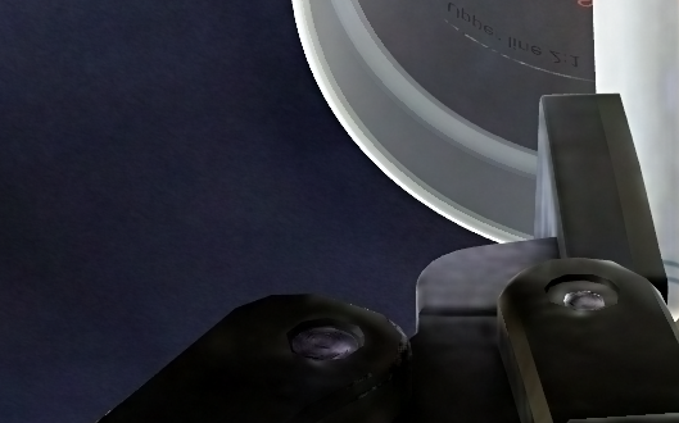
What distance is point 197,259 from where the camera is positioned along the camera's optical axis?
2.393ft

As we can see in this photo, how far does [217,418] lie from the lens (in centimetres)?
11.6

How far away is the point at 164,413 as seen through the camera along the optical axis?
0.383ft

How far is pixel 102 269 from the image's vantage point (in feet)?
2.406

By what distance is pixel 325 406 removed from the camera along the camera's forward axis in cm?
11.8

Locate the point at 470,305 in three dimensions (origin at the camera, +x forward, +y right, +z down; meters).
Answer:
(0.139, 0.010, 0.007)

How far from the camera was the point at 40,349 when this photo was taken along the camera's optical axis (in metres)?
0.766

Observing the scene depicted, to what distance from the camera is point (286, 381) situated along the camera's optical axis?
120mm

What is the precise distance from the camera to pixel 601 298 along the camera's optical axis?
0.130m

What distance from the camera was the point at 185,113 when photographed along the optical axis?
0.678 m
